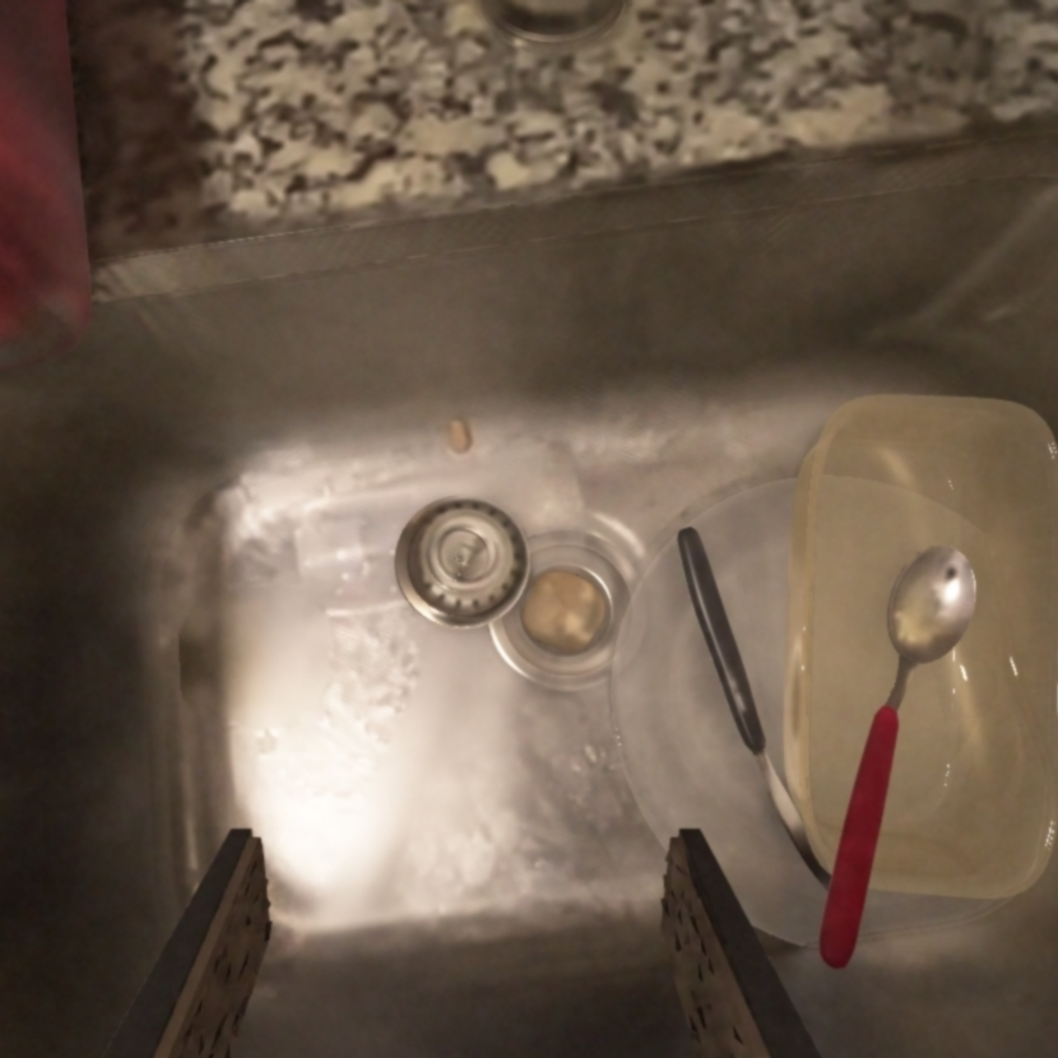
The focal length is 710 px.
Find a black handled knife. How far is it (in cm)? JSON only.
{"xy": [717, 625], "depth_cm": 34.2}
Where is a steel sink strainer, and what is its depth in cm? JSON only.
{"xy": [443, 577], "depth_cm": 36.7}
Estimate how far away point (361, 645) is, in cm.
37.9
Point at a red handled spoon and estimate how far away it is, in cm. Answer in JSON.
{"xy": [931, 577], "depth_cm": 34.7}
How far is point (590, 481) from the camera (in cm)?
39.1
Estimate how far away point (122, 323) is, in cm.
25.0
